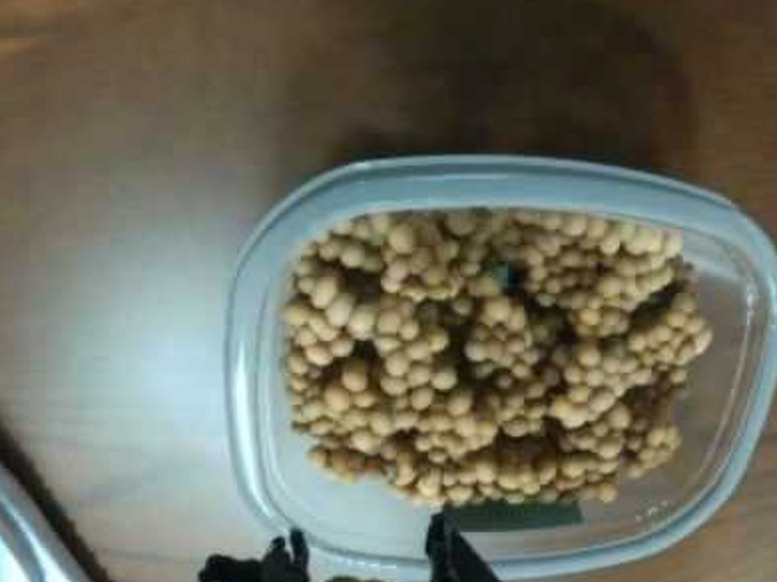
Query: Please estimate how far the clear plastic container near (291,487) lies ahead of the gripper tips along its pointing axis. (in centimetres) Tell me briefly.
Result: About 6.2 centimetres.
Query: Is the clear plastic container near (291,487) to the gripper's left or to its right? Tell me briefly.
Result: It's left for the clear plastic container near (291,487).
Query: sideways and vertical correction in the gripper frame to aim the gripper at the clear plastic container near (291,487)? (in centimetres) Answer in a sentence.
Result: It's 2.0 centimetres left and 2.9 centimetres down in the gripper's frame.
